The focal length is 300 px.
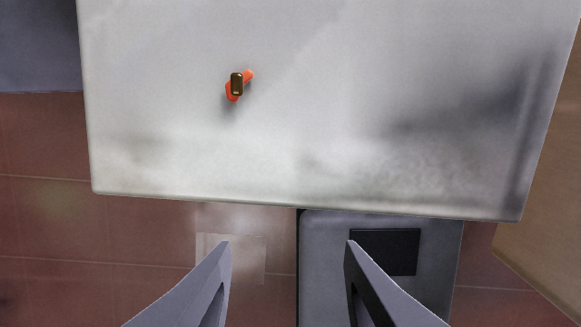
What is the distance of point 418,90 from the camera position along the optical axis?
0.641 feet

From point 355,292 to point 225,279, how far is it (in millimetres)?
46

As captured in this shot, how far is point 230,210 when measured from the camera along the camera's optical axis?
1.02 metres

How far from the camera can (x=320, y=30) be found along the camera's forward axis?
186mm

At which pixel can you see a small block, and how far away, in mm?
[236,78], 178 mm

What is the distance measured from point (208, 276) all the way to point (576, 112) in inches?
15.15

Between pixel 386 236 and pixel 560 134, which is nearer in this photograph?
pixel 560 134

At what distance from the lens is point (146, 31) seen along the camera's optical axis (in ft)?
0.60

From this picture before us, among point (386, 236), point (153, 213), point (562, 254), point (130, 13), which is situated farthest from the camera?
point (153, 213)

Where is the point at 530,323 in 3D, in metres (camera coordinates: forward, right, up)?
(1.155, 0.921, -0.615)

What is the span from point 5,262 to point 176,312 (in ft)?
4.67

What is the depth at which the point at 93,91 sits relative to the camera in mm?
193

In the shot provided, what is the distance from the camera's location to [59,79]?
0.63 metres

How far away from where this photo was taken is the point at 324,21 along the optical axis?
0.605 feet

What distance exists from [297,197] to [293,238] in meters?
0.87

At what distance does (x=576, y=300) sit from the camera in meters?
0.28

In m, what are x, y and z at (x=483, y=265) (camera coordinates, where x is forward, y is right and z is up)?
(1.088, 0.697, -0.369)

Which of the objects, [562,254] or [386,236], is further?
[386,236]
